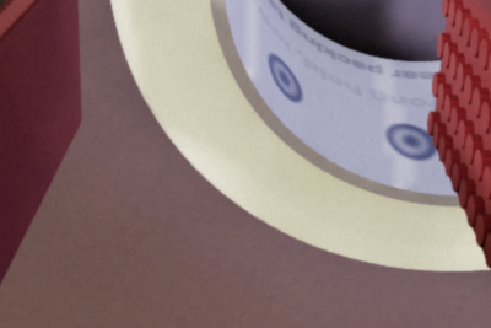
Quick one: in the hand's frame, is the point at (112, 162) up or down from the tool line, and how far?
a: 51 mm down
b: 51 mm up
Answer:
a
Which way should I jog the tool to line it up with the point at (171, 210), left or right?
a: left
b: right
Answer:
a
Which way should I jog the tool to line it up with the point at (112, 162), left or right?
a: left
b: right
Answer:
a
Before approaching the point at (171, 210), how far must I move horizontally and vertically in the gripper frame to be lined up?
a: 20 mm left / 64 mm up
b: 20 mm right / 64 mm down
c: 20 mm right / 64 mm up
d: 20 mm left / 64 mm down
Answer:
d
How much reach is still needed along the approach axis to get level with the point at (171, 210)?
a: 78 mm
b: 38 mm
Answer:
a
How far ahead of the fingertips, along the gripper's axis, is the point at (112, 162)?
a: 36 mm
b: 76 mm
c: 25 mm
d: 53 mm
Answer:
b
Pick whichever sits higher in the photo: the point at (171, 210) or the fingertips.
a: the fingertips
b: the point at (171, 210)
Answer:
a
